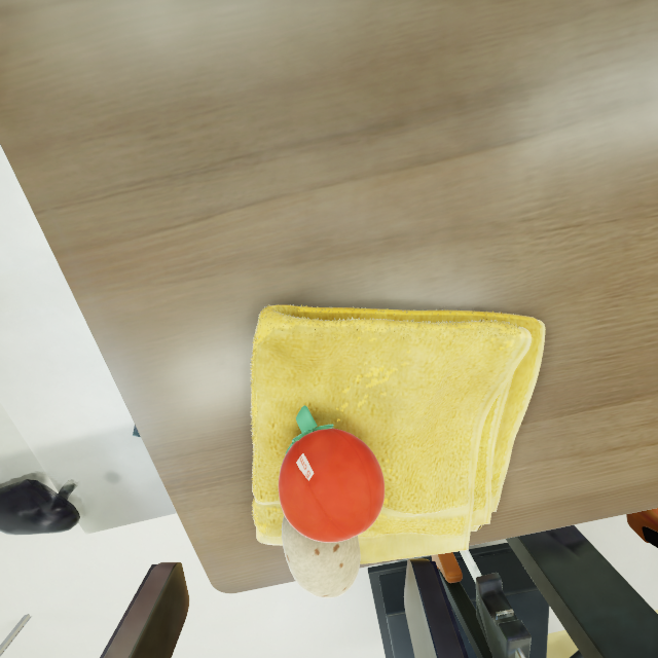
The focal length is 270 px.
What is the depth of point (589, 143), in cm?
14.7
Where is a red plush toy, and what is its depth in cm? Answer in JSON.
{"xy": [320, 483], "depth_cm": 11.9}
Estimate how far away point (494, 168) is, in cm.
14.8
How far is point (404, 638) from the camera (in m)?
0.782
